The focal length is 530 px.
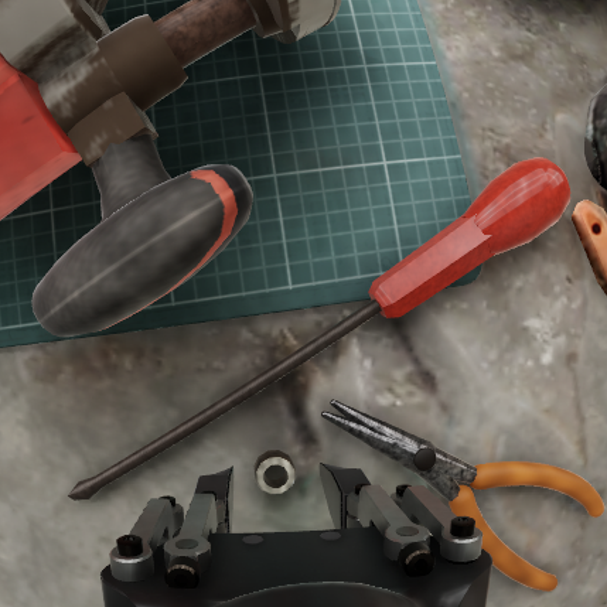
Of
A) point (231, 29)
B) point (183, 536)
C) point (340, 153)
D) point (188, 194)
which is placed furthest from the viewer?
point (340, 153)

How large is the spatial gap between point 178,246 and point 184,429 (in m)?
0.102

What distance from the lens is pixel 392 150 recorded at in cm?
24.9

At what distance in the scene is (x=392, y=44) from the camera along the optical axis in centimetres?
25.5

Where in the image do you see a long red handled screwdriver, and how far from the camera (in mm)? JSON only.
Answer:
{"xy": [512, 212], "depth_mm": 223}

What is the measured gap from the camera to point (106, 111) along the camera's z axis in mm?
166

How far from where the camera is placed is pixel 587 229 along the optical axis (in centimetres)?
25.3

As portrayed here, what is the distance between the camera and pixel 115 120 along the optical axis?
0.167 meters

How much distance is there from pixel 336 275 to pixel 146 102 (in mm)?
113

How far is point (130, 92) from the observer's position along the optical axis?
6.59 inches

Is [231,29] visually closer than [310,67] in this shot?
Yes

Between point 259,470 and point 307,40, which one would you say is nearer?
point 259,470

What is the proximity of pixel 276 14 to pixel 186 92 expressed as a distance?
3.62 inches

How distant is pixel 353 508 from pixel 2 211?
0.551ft

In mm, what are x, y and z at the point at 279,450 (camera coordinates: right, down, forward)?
(-10, 67, 236)

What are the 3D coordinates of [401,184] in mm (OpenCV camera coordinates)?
(47, -56, 248)

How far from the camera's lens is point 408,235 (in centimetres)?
24.7

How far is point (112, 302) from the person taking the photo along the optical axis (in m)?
0.160
